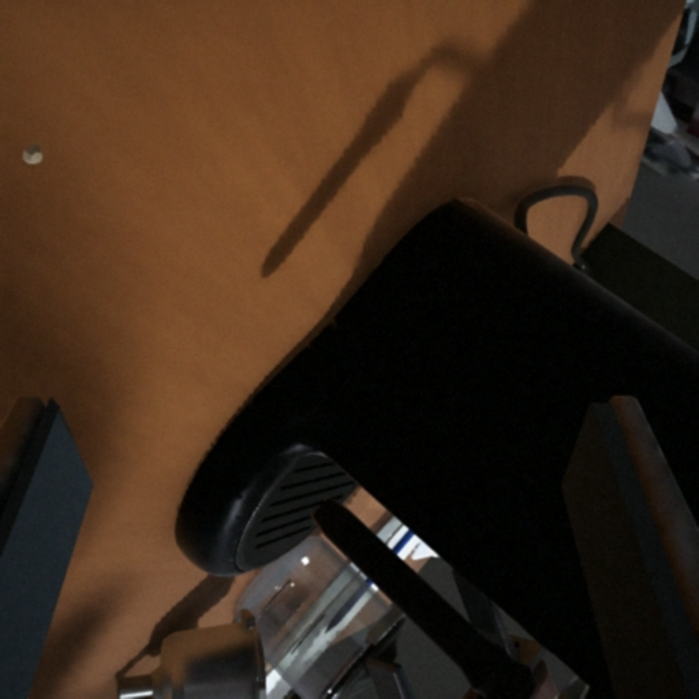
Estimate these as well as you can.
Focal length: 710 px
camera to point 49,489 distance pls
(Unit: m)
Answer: Close to 0.102 m.
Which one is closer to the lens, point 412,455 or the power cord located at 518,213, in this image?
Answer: Point 412,455 is nearer.
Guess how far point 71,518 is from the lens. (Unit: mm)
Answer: Around 110 mm.
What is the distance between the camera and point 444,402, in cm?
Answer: It's about 28.4 cm away.
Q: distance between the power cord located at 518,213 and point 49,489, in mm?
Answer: Close to 312 mm.
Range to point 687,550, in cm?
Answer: Maybe 8.6 cm.
